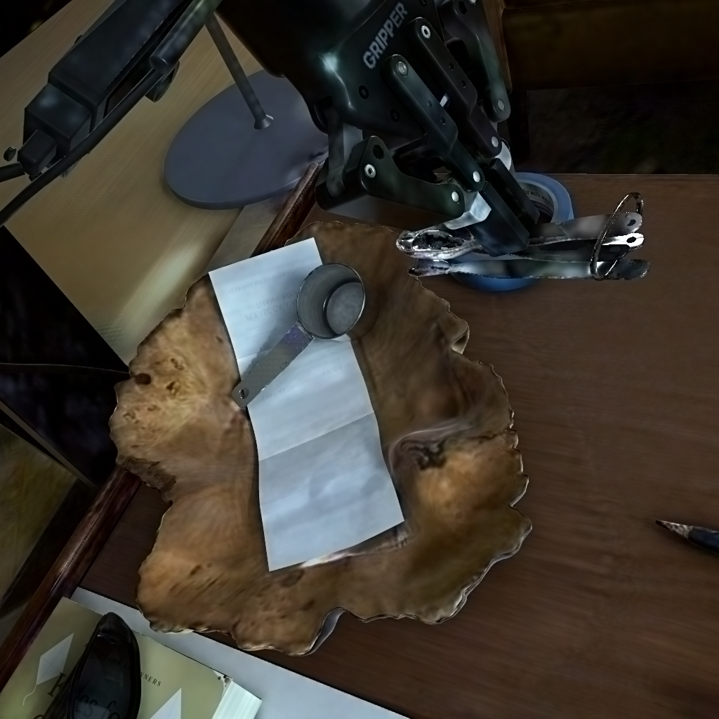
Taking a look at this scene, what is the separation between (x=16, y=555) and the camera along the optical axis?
112.1 centimetres

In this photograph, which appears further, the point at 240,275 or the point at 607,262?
the point at 240,275

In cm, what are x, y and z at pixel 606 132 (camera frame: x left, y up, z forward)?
(-38.6, 35.5, 122.9)

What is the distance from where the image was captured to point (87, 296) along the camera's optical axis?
146.4cm

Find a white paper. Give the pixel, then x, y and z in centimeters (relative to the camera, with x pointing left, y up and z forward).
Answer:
[302,481], at (3.3, -7.2, 46.2)

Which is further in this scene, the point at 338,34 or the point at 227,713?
the point at 227,713

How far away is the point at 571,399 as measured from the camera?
466mm

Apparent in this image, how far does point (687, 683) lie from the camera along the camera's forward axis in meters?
0.353

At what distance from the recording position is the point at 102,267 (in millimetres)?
1508

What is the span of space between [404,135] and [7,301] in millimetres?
436

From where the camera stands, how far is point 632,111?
1.238 meters

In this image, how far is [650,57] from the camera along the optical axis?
999mm

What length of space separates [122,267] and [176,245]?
114 millimetres

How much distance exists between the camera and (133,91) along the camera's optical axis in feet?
0.839

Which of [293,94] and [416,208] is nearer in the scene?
[416,208]

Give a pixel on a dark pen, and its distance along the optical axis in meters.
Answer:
(698, 538), 0.381 meters

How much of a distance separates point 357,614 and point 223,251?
108.5 cm

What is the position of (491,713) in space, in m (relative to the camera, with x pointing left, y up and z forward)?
(-0.063, -0.168, 0.373)

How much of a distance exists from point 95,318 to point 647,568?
1.208 meters
